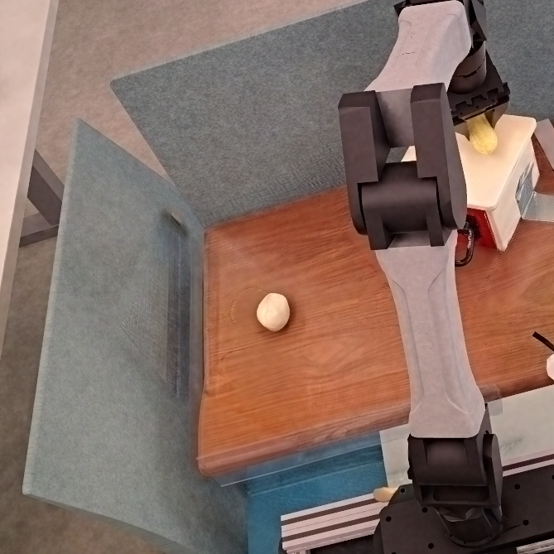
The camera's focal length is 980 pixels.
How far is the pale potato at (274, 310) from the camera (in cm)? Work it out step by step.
True size ≈ 4.7 cm
Edges: (265, 326), (283, 296)
Size in pixels = √((283 - 265)² + (326 - 296)²) = 35 px
Distance = focal length · true size / size in pixels = 980 · 4.7 / 35 = 131.6 cm
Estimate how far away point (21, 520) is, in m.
2.033
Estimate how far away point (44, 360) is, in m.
1.173
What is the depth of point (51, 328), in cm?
120.7
